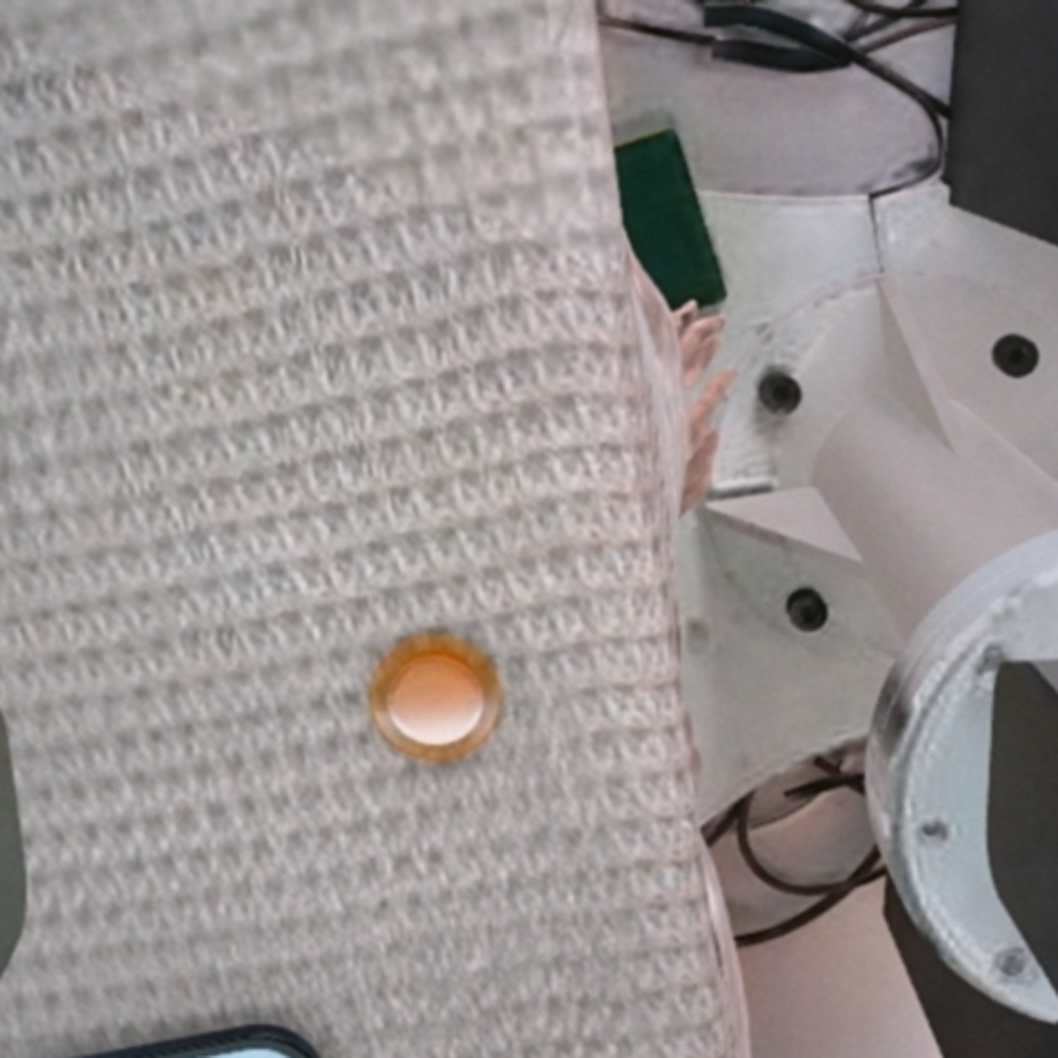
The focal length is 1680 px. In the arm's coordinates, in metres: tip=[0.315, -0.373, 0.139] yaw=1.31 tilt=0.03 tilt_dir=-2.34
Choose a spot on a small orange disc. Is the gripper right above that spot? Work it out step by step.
Small orange disc: at (423, 721)
Spot straight below the gripper: (510, 342)
Error right in the picture ≈ -0.022 m
Error up in the picture ≈ -0.085 m
Picture right, in the arm's axes = (cos(yaw), sin(yaw)) = (cos(1.31), sin(1.31)) = (0.258, 0.966)
Picture up, in the arm's axes = (-sin(yaw), cos(yaw)) = (-0.966, 0.258)
Move = error right × picture right + error up × picture up = -0.022 × (0.258, 0.966) + (-0.085) × (-0.966, 0.258) = (0.076, -0.043) m
Goal = tip + move = (0.315, -0.373) + (0.076, -0.043) = (0.391, -0.416) m
Distance to move = √(0.076² + (-0.043)²) = 0.087 m
Lined up (within 0.02 m)? 0.087 ≥ 0.02, so no
